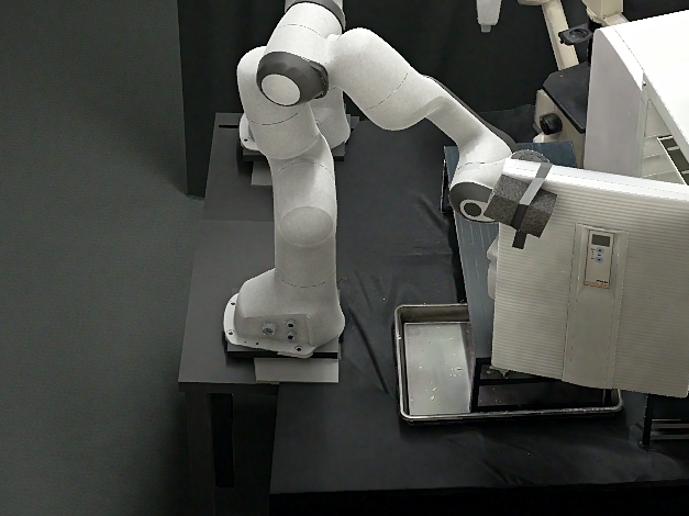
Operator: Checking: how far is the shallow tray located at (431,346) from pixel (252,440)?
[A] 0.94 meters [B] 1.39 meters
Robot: A
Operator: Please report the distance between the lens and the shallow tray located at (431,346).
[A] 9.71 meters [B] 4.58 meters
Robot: B
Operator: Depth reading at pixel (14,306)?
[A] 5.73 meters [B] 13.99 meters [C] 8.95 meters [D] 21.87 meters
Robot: A
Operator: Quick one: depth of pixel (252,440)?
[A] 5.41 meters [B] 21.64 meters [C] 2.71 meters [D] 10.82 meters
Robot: A
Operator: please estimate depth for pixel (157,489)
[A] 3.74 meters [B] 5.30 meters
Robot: B
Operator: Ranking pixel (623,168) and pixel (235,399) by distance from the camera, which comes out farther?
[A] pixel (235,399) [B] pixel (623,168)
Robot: A
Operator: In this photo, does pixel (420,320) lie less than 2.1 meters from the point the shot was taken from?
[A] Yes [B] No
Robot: B
